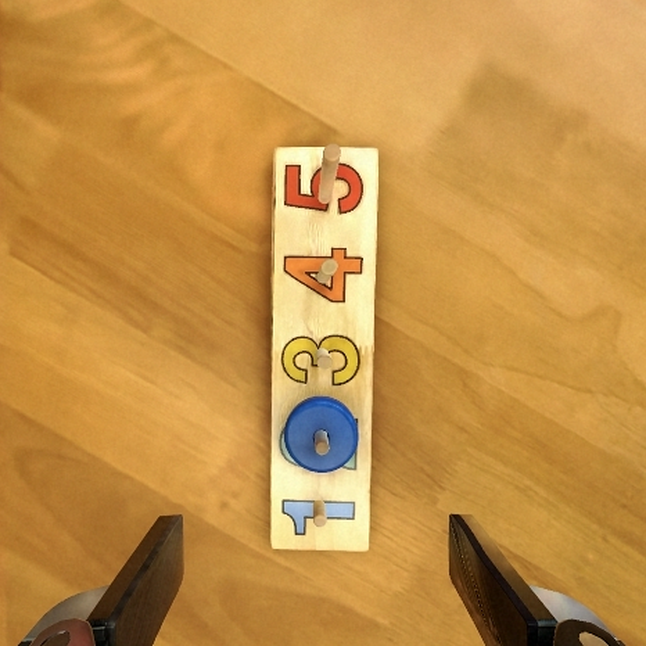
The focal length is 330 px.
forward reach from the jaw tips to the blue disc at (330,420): 0.05 meters
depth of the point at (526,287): 0.19 meters
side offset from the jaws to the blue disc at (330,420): right 0.01 meters
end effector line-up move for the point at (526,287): right 0.12 meters and up 0.09 meters
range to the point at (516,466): 0.19 meters
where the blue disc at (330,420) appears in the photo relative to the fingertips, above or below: above
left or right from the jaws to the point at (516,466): right
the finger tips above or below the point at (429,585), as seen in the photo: above
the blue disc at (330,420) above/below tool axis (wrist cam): up 0.02 meters
